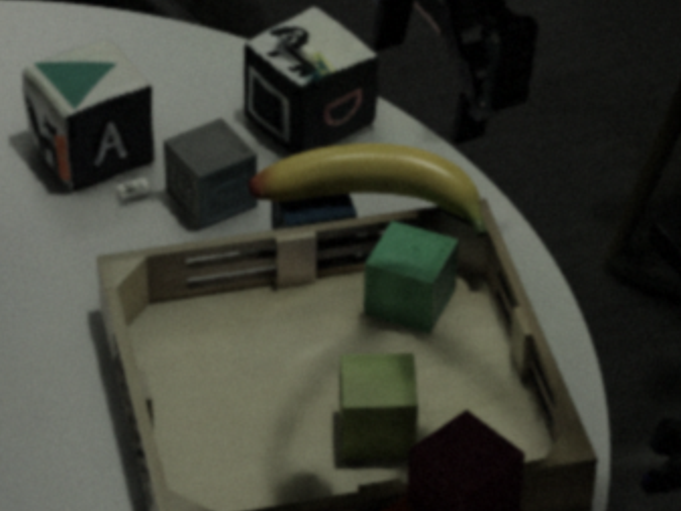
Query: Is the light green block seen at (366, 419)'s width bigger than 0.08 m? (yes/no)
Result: no
